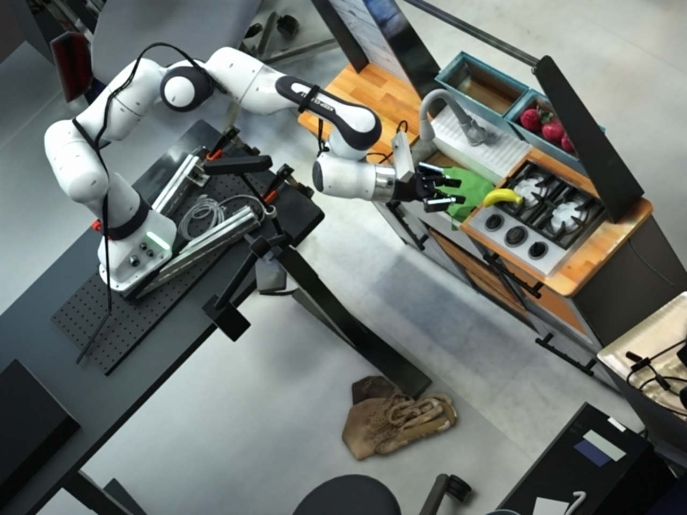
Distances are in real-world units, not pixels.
- distance the spot at [330, 69] to the spot at [498, 318]: 131 cm
- the toy radish seen at [533, 121] observed depth: 396 cm
- measured depth of the grey faucet seen at [430, 135]: 413 cm
- closer one (the spot at [655, 289], the spot at [428, 42]): the spot at [655, 289]
